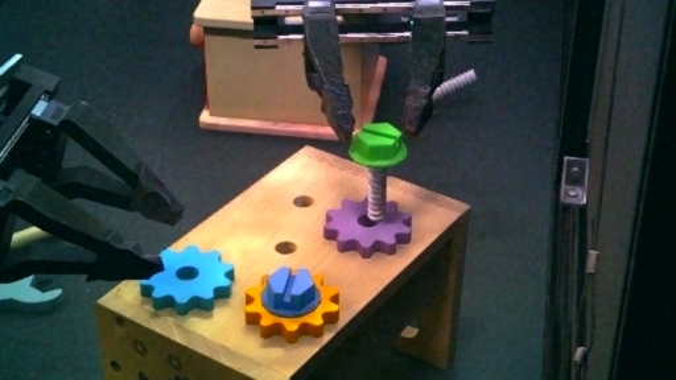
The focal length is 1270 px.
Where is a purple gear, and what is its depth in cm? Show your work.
Pixel: (355, 238)
Endpoints: (323, 227), (410, 227)
Apparent size = 410 - 323 = 87 px
Physical size ~ 5.2 cm
Distance = focal length * physical size / apparent size = 1270 * 5.2 / 87 = 75.9 cm
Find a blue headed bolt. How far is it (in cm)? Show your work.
Pixel: (292, 298)
Endpoints: (261, 292), (320, 292)
Apparent size = 320 - 261 = 59 px
Physical size ~ 3.3 cm
Distance = focal length * physical size / apparent size = 1270 * 3.3 / 59 = 71.0 cm
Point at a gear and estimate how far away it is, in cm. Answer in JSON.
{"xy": [325, 313], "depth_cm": 69.3}
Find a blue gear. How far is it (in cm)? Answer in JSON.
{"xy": [206, 275], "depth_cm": 71.8}
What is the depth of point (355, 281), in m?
0.73
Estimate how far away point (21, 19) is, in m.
1.29
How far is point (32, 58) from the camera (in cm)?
122.3
